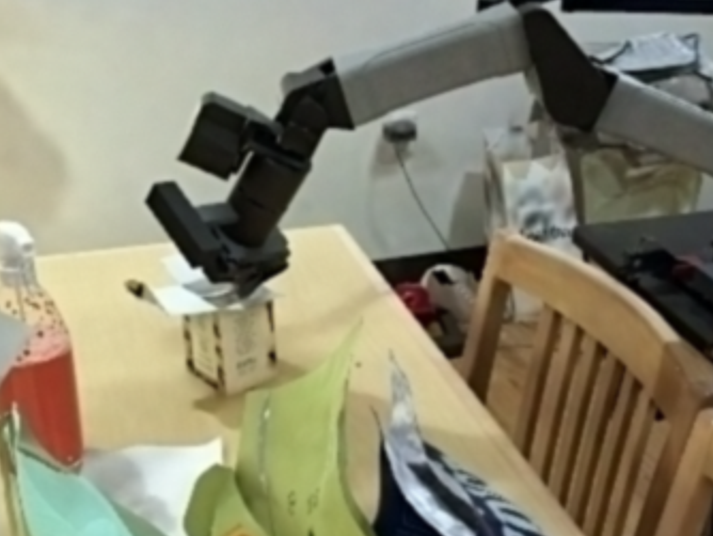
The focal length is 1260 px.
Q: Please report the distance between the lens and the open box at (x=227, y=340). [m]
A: 1.36 m
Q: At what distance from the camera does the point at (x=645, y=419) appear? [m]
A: 1.31 m
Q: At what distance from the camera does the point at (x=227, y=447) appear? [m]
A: 1.29 m
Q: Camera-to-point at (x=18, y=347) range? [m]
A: 1.02 m
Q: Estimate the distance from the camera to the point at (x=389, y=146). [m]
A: 3.33 m
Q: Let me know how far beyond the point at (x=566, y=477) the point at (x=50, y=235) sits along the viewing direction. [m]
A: 1.64 m
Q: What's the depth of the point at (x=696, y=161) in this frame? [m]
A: 1.26 m
